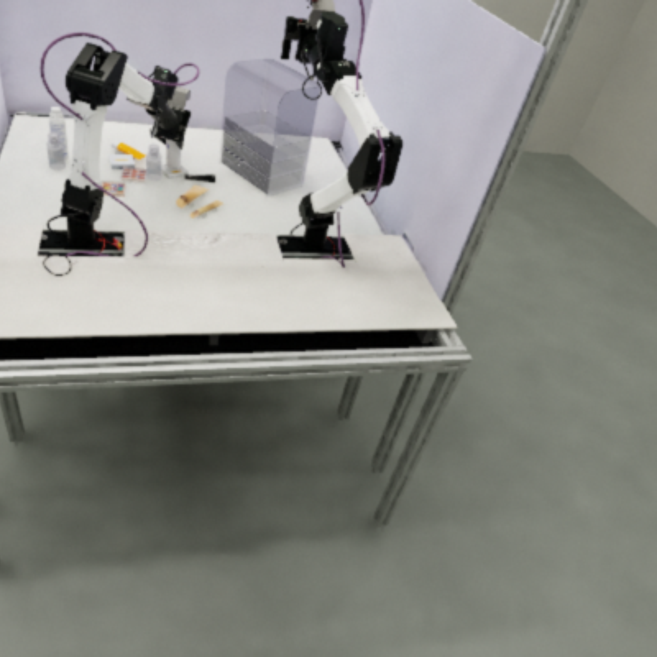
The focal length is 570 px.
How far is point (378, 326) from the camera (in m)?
1.375
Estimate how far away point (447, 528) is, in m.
1.889
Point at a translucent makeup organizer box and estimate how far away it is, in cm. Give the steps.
Position in the image: (286, 124)
Edges: (254, 187), (277, 60)
Apparent size = sqrt((277 - 254)**2 + (187 - 60)**2) = 129 px
Real size ~ 38.7 cm
Depth = focal length * real size / apparent size = 570 * 38.7 / 129 = 171.0 cm
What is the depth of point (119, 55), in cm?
127.2
